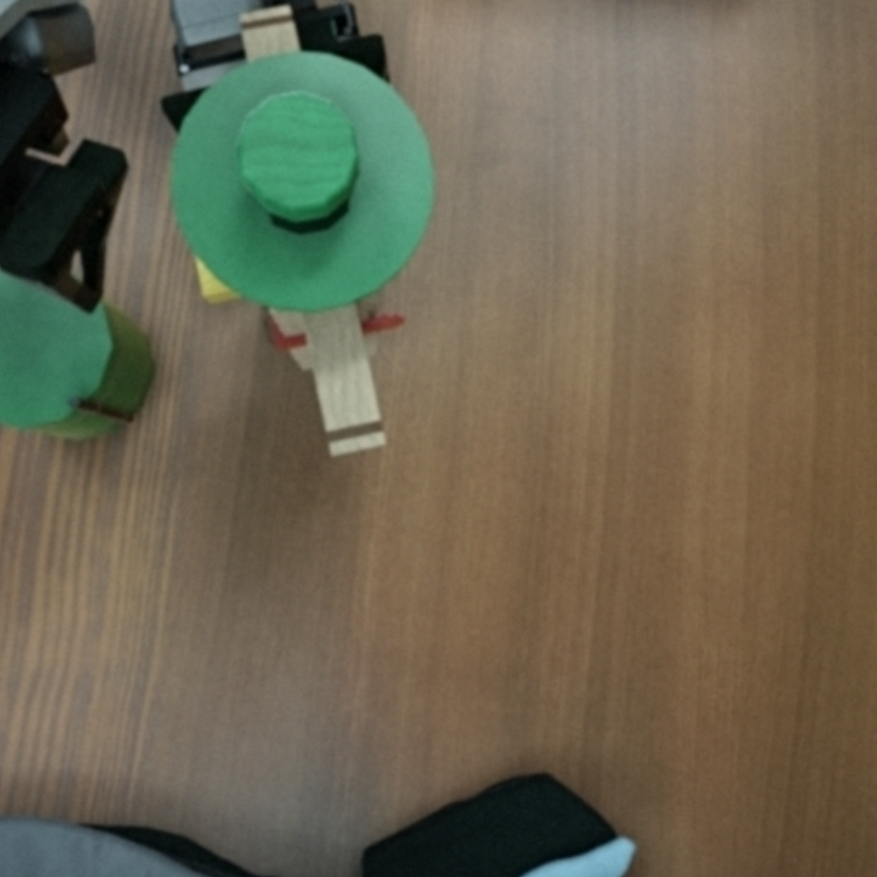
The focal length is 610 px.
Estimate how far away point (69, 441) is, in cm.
39.3
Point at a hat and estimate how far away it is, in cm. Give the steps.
Pixel: (320, 170)
Edges: (176, 139), (427, 223)
Size in the image = √((427 − 176)² + (223 − 139)²) = 265 px
Real size ≈ 9.4 cm
Depth = focal length × real size / size in the image = 610 × 9.4 / 265 = 21.6 cm
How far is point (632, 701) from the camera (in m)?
0.390
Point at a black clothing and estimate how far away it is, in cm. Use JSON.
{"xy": [532, 805], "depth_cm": 35.8}
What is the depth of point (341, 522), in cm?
39.4
